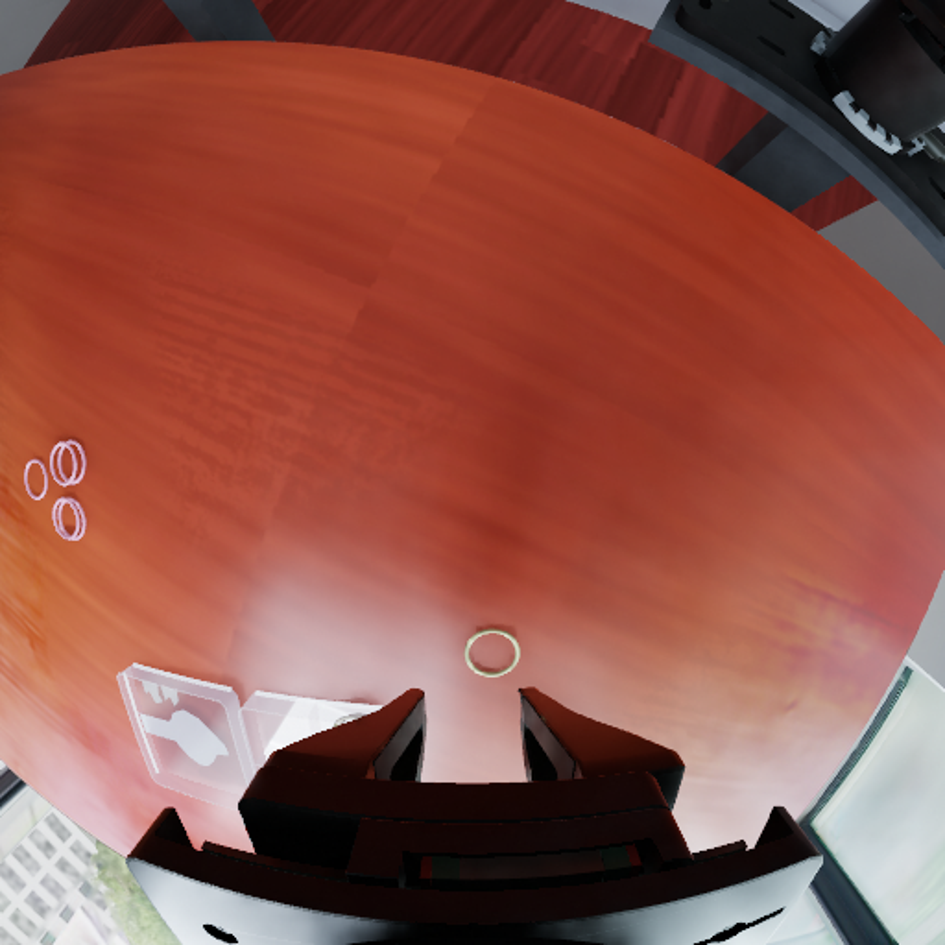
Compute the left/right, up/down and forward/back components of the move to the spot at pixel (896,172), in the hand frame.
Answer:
200mm right, 216mm up, 9mm forward
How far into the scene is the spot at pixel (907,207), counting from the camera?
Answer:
135mm
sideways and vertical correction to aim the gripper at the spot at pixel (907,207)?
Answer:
212mm right, 203mm up
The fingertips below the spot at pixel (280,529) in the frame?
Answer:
yes
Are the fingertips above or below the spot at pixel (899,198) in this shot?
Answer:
below
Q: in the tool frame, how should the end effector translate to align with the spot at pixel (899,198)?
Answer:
206mm right, 206mm up
